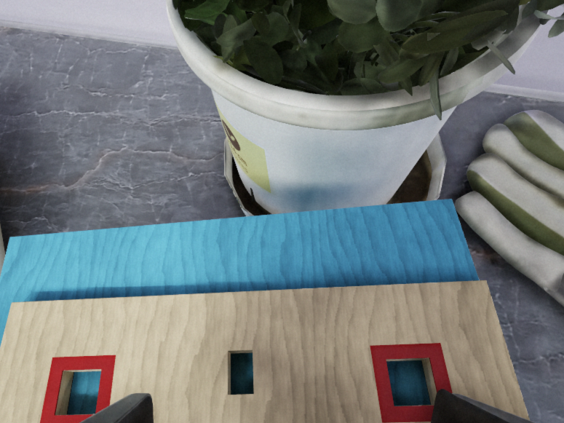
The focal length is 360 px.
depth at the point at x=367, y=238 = 130 millimeters
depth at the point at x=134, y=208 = 285 millimeters
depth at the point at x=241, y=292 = 114 millimeters
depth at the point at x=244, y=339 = 107 millimeters
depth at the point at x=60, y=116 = 332 millimeters
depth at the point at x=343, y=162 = 186 millimeters
